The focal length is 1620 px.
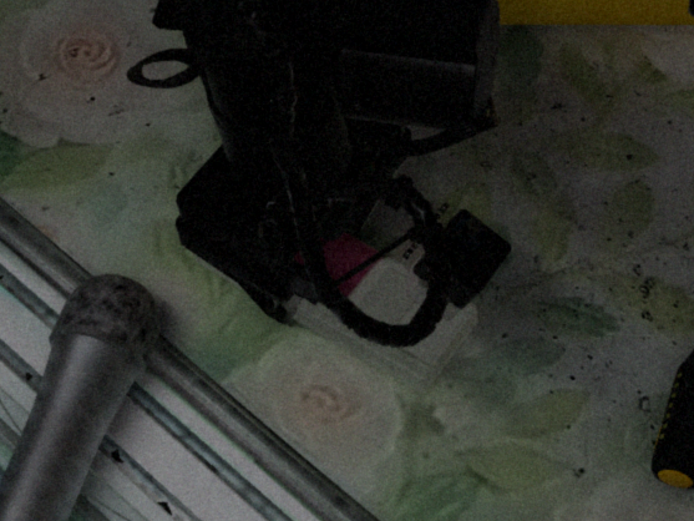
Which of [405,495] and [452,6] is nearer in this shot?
[452,6]

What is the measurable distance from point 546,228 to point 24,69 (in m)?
0.318

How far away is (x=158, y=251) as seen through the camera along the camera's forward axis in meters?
0.871

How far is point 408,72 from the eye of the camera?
2.192 ft

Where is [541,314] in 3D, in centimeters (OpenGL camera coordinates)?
(10.1, -2.8, -83.8)

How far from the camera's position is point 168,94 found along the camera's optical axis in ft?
3.044

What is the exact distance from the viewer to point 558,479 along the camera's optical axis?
788mm

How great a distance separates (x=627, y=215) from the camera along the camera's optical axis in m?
0.868

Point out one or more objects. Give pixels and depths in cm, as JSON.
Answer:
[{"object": "silver microphone", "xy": [99, 322], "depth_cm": 79.3}]

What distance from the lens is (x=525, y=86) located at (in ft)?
3.009

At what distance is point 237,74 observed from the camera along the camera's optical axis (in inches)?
26.97

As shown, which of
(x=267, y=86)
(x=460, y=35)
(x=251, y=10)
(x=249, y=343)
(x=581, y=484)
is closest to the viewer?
(x=251, y=10)

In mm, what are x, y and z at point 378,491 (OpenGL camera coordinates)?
(15, -113, -790)

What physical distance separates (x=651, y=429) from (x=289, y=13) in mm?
289

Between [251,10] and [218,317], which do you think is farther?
[218,317]

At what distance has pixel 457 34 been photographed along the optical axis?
2.123 ft

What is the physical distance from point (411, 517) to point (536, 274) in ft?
0.498

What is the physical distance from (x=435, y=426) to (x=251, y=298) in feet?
0.401
